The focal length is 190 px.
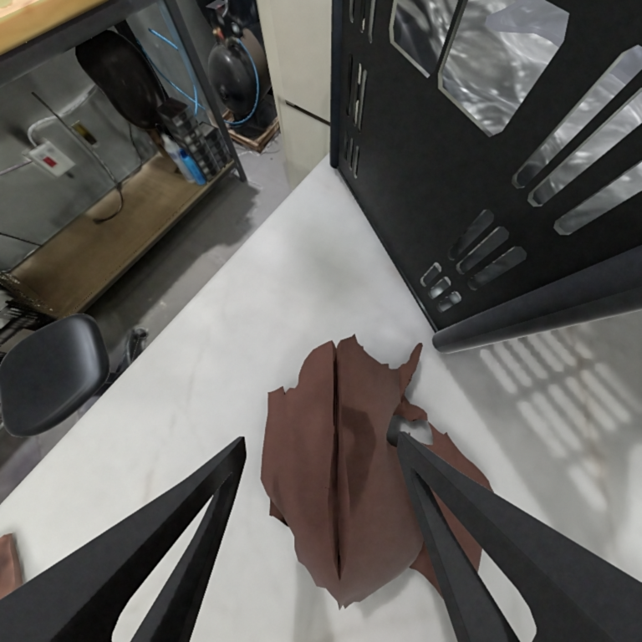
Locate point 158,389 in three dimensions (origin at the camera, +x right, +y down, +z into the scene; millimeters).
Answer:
(-151, 63, 175)

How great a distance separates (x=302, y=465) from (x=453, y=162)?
193 mm

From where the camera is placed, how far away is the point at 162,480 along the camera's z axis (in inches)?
6.01

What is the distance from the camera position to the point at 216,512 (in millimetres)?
77

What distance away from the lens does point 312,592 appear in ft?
0.43

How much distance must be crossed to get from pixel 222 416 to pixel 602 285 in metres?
0.23

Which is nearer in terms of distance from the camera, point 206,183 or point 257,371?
point 257,371

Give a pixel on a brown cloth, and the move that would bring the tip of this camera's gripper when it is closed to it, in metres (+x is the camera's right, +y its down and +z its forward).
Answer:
(359, 521), offset (0.018, 0.030, -0.010)

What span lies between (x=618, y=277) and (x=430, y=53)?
0.21 meters

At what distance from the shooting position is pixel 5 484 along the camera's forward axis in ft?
3.05

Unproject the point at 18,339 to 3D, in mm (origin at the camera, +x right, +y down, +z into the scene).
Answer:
(-1493, 93, 927)

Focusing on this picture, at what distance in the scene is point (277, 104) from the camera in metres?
1.00

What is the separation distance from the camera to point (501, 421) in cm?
15.8

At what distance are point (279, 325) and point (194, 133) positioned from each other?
1.60 m

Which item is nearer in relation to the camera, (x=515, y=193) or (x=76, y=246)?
(x=515, y=193)

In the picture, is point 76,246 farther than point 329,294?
Yes

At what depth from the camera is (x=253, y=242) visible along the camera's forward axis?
0.22 metres

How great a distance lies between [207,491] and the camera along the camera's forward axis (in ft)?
0.22

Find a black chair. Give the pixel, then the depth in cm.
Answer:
(28,372), 71.4 cm
